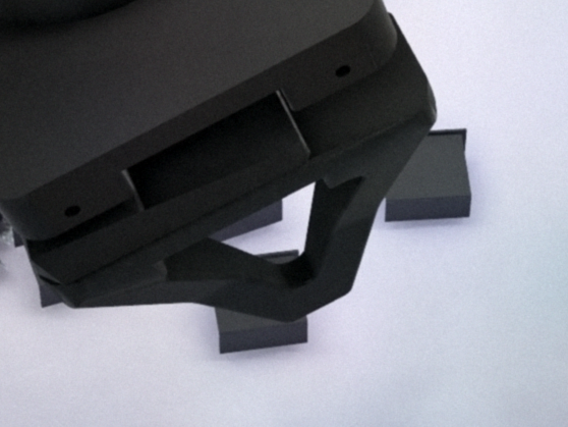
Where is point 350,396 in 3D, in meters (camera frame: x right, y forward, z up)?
(0.015, 0.551, -0.042)

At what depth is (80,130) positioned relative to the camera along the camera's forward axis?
0.347 m

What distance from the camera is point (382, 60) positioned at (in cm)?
35.3

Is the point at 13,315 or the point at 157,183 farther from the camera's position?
the point at 13,315

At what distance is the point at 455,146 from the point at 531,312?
0.048m

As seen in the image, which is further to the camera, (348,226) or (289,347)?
(289,347)

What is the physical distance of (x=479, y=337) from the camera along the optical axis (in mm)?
562

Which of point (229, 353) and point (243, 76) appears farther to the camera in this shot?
point (229, 353)

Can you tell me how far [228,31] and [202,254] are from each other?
2.57 inches

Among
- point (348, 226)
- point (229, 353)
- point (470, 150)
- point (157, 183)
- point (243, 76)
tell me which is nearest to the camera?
point (243, 76)

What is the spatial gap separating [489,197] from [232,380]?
0.083 metres

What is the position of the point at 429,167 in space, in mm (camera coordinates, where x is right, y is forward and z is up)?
(35, 582, 11)

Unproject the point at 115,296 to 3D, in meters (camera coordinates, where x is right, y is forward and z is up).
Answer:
(-0.027, 0.380, -0.013)

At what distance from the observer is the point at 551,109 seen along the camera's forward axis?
1.989 ft

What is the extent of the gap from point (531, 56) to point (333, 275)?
0.204 metres

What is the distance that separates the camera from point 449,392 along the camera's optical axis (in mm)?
552

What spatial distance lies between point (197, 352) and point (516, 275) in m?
0.079

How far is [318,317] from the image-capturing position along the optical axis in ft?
1.859

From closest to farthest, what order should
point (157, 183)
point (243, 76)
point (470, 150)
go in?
point (243, 76) → point (157, 183) → point (470, 150)

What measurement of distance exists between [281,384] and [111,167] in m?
0.213

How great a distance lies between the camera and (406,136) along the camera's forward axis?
1.218 feet

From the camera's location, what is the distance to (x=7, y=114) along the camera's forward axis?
0.353 metres

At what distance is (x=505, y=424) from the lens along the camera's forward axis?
1.791ft
